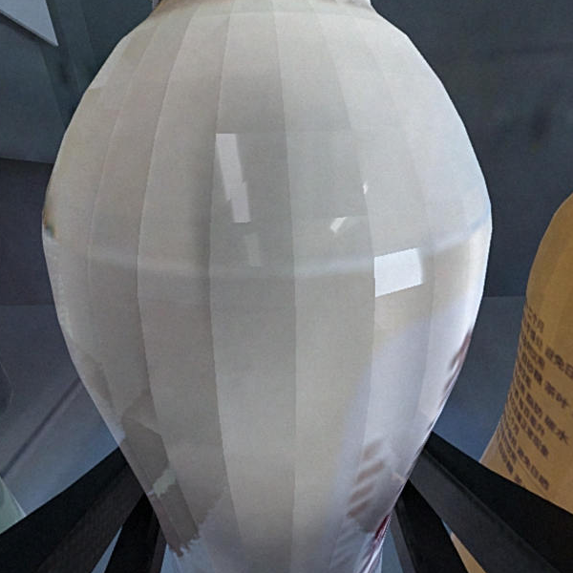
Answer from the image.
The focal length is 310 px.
the pale milk tea bottle at (225,191) distance from lens (mm) = 23
measured depth of the spot at (202,359) (mm) = 26
depth order the spot at (149,327) vs the spot at (535,476) - farther = spot at (535,476)
